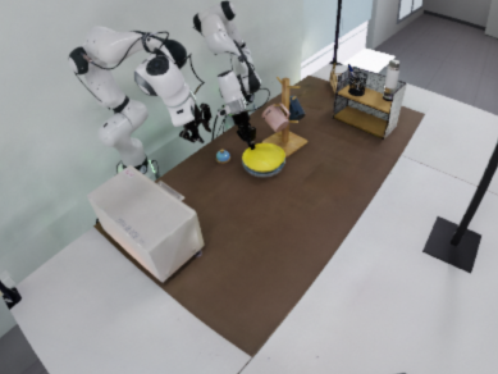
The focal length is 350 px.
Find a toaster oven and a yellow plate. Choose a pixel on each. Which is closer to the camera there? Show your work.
Toaster oven: at (118, 204), depth ≈ 104.4 cm
Yellow plate: at (264, 151), depth ≈ 153.0 cm
Depths: 104.4 < 153.0
Closer to the camera: toaster oven
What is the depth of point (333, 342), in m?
0.883
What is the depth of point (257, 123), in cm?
178.1
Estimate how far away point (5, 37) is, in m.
1.101
